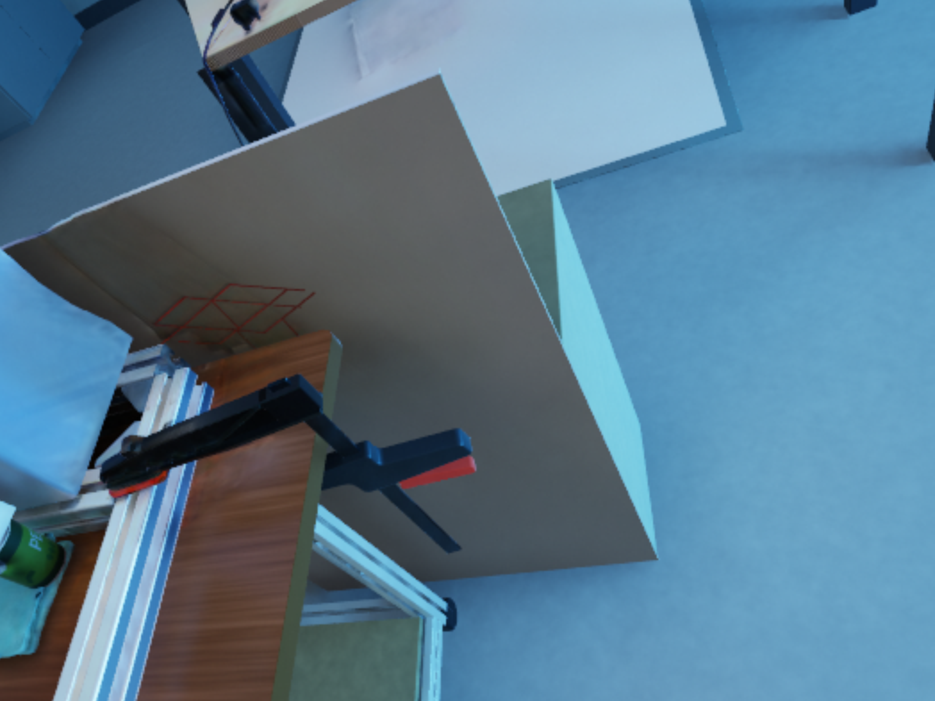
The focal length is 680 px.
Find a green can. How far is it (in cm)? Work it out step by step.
Position in the image: (33, 568)
Edge pixels: (6, 579), (26, 526)
Apparent span = sqrt((26 - 6)^2 + (579 - 526)^2) = 57 px
Physical span: about 4.3 cm
Depth = focal length * physical span / apparent span = 680 * 4.3 / 57 = 51.3 cm
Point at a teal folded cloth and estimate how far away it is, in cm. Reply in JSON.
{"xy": [15, 616], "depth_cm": 56.6}
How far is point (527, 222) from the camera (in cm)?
78.5
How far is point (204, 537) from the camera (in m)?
0.533
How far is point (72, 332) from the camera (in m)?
0.583
